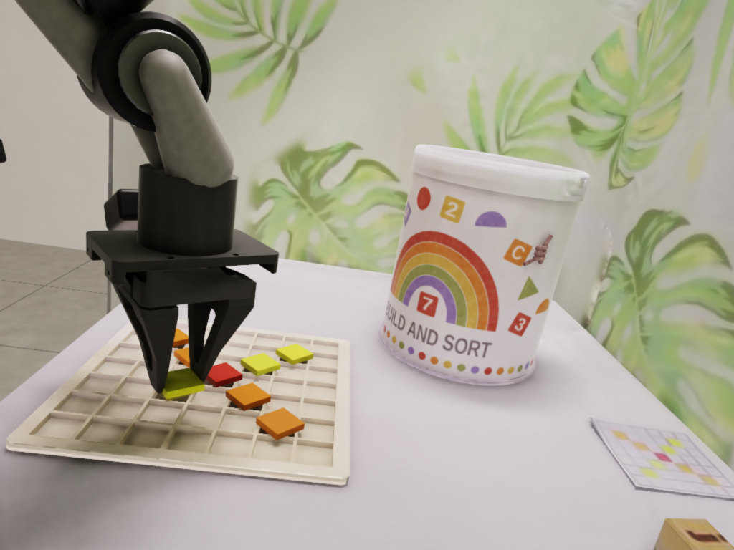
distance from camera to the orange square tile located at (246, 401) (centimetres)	41
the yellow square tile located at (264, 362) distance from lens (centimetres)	48
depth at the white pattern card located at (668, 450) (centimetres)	46
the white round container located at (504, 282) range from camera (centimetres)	49
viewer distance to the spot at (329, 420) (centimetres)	41
